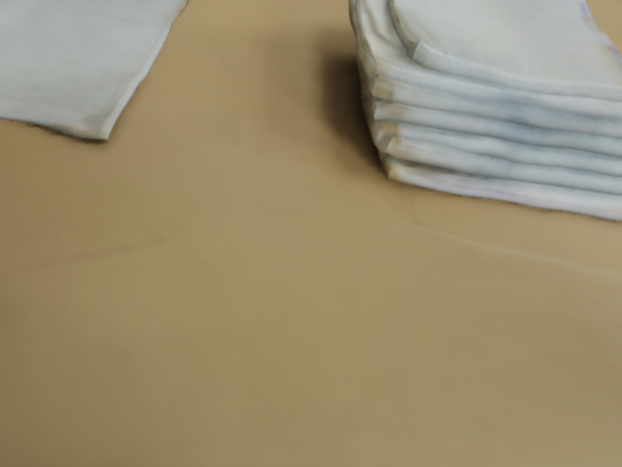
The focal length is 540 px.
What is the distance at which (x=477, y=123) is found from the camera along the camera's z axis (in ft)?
1.054

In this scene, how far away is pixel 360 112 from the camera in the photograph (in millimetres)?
380

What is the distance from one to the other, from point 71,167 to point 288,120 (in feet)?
0.457

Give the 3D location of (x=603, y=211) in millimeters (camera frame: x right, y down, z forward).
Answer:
(186, -14, 346)

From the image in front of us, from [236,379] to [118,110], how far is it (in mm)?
186

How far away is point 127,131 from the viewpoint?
31.1cm

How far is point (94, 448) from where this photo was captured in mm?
186

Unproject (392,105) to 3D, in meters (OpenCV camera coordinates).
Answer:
(0.048, -0.075, 0.318)

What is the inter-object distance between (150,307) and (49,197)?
3.30 inches

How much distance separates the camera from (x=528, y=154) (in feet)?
1.101

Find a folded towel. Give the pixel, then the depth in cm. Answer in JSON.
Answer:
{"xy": [583, 123], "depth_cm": 33.5}

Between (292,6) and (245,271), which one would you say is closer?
(245,271)

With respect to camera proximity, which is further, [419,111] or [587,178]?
[587,178]

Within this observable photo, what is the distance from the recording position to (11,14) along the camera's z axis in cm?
36.9

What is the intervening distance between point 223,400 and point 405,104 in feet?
0.659

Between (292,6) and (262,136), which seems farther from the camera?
(292,6)

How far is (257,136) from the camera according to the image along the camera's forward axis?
0.334 m

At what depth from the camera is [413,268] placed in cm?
28.2
